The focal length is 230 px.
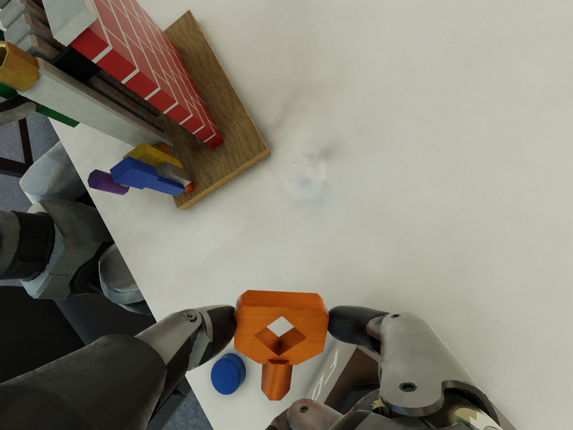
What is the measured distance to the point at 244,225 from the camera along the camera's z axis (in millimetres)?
236

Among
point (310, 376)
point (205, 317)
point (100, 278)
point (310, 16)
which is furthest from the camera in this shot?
point (100, 278)

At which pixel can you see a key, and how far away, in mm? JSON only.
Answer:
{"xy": [258, 305], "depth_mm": 83}

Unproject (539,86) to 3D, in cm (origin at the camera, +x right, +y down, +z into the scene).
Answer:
(20.4, -10.4, 18.3)

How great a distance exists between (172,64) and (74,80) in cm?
9.2

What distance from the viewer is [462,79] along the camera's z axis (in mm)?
199

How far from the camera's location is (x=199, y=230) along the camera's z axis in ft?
0.819

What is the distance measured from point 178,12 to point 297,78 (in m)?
0.209

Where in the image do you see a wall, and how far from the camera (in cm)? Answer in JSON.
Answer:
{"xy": [164, 78], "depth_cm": 17.7}

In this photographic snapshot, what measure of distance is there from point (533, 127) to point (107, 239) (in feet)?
1.635

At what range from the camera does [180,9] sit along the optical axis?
304 millimetres

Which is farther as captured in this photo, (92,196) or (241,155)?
(92,196)

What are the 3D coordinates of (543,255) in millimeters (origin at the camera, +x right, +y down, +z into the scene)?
(190, 30, 168)

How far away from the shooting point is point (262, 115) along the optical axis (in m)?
0.248

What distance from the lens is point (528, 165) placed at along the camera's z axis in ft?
0.583

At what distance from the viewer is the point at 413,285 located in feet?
0.616

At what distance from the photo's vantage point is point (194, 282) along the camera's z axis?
24.3 centimetres

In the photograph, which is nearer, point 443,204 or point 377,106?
point 443,204

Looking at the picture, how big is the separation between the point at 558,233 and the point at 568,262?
0.071 feet
